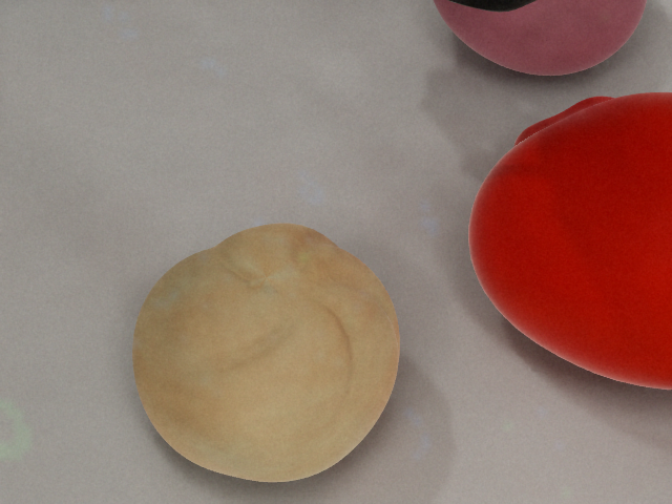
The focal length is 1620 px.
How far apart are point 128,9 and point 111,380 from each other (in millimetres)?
150

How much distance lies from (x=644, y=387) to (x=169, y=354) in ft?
0.387

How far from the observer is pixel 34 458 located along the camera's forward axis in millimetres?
368

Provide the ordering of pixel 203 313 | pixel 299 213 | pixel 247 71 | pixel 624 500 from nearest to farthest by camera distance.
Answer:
1. pixel 203 313
2. pixel 624 500
3. pixel 299 213
4. pixel 247 71

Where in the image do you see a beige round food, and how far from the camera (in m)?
(246, 349), 0.327 m

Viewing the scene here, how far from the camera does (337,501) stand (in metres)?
0.359

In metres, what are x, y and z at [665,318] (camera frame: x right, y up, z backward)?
(0.069, -0.014, -0.340)

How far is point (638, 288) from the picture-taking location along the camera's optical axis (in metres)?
0.339

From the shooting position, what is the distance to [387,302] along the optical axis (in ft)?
1.155

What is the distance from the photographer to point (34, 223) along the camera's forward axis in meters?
0.424

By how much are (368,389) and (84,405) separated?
0.079 metres

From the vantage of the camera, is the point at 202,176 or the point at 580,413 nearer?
the point at 580,413

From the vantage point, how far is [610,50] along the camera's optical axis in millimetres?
448

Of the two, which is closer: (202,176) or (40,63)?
(202,176)

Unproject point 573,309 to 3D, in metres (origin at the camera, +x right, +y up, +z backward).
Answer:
(0.051, -0.012, -0.349)

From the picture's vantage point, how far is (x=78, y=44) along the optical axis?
480 mm

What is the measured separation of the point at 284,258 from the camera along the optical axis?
340 millimetres

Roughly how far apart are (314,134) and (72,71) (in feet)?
0.248
